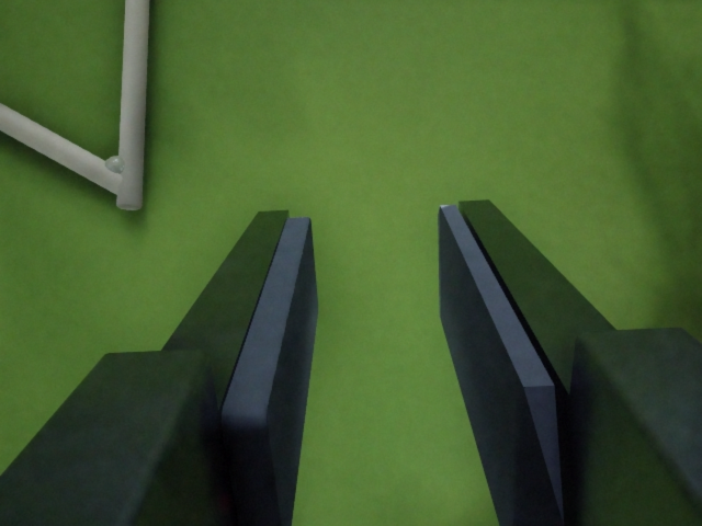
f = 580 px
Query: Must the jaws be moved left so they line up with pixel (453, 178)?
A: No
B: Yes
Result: A
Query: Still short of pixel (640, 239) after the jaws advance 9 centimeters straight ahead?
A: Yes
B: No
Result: B
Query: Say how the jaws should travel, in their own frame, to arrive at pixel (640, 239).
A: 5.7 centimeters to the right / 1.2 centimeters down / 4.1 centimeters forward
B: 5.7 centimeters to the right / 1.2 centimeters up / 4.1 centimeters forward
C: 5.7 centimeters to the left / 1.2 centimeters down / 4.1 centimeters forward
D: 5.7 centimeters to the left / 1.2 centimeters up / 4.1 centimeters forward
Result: A
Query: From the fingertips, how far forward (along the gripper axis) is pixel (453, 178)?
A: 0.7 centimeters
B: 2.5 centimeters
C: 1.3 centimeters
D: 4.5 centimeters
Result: D
